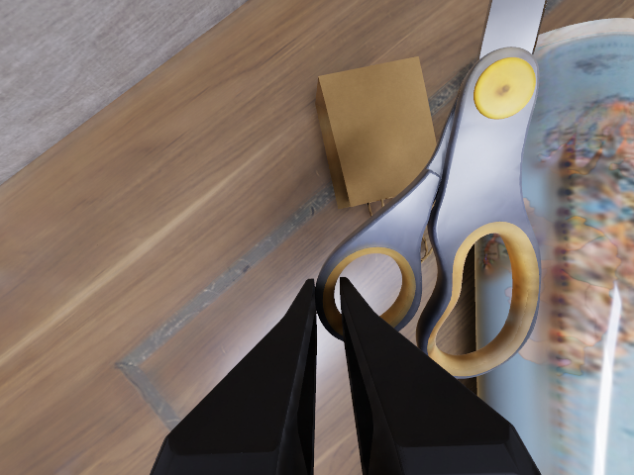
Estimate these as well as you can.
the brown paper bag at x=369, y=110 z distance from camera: 28.6 cm
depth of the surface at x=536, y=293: 9.2 cm
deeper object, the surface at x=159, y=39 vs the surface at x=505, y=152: the surface at x=159, y=39
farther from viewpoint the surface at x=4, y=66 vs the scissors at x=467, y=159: the surface at x=4, y=66
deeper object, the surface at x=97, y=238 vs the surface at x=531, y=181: the surface at x=97, y=238
